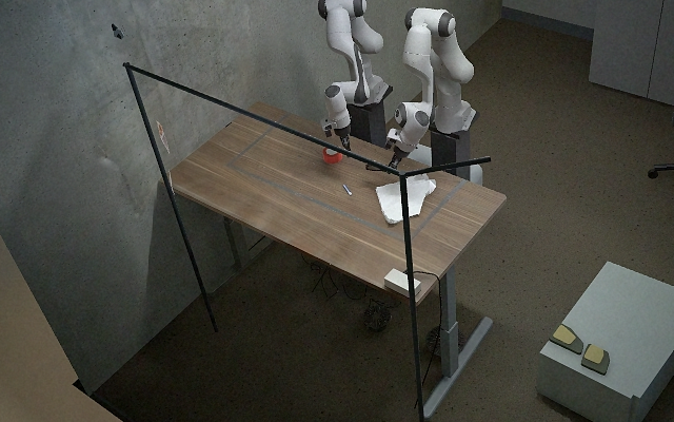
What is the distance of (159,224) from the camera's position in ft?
13.461

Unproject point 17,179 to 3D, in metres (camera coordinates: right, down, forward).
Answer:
(-1.286, -0.125, 3.340)

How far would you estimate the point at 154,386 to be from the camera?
4148 mm

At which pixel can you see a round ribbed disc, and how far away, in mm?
(379, 319), 4221 mm

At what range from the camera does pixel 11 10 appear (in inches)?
120.02

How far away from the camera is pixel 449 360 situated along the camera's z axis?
384.9 cm

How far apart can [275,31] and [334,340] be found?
1611mm

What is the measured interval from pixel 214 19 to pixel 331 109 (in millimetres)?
776

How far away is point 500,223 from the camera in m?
4.706

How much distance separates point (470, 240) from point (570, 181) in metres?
1.680

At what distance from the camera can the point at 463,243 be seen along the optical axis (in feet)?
11.289

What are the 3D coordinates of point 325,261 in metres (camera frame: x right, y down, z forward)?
(-0.046, 0.208, 3.456)

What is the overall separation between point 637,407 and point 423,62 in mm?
1704

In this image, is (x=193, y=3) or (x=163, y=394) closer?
(x=193, y=3)

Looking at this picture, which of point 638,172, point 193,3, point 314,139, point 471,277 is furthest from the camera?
point 638,172

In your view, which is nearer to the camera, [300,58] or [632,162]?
[300,58]

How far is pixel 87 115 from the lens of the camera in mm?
3506

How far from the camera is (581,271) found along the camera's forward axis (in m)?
4.376
